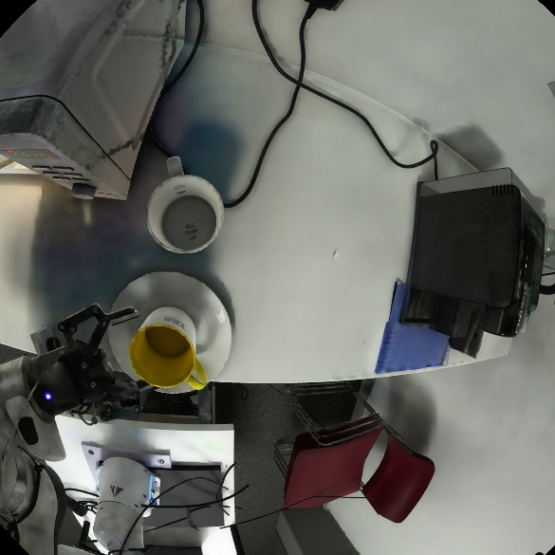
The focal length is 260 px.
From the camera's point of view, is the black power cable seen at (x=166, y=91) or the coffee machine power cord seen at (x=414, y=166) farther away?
The coffee machine power cord is farther.
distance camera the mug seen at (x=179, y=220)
The mug seen at (x=179, y=220) sits about 34.9 centimetres away.
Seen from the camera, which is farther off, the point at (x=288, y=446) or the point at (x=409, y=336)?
The point at (x=288, y=446), by depth.
